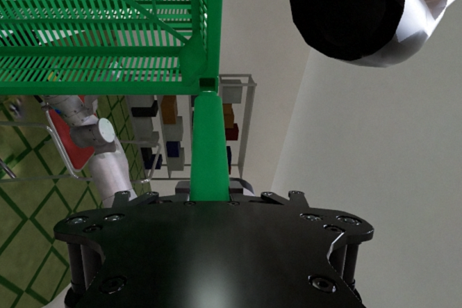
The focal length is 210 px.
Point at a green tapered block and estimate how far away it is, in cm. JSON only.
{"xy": [212, 126], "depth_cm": 14.8}
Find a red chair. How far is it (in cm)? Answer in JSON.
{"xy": [66, 145], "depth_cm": 105.3}
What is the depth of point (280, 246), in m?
0.048
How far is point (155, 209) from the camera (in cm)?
7.1
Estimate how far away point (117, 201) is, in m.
0.091
